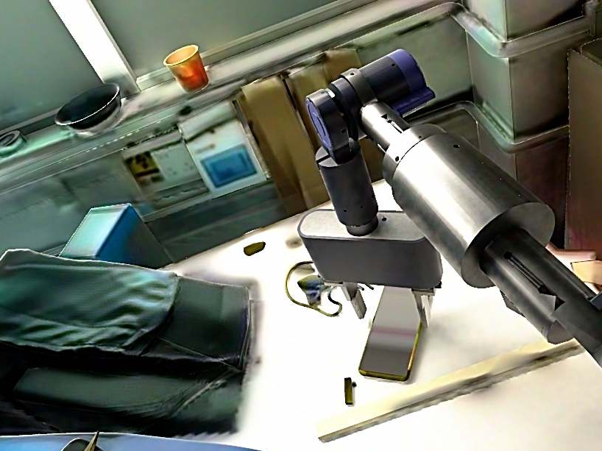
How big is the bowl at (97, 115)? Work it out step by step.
True size ≈ 12.6 cm
Edges: (62, 126), (120, 97)
Size in the image = √((120 − 62)² + (126 − 97)²) = 65 px
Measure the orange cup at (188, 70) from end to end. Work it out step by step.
True size ≈ 9.3 cm
Edges: (178, 49), (198, 90)
Size in the image = √((198 − 178)² + (90 − 49)²) = 46 px
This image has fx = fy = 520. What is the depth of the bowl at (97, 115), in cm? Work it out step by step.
Distance = focal length × true size ÷ size in the image = 520 × 12.6 ÷ 65 = 100.8 cm
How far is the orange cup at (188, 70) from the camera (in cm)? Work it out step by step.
Distance = focal length × true size ÷ size in the image = 520 × 9.3 ÷ 46 = 105.1 cm
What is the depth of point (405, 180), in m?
0.38
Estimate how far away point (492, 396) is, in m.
0.60
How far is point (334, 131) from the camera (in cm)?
47.5
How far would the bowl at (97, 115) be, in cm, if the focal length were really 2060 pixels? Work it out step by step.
Distance = focal length × true size ÷ size in the image = 2060 × 12.6 ÷ 65 = 399.3 cm
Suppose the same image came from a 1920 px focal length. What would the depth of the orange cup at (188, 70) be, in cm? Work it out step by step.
Distance = focal length × true size ÷ size in the image = 1920 × 9.3 ÷ 46 = 388.2 cm
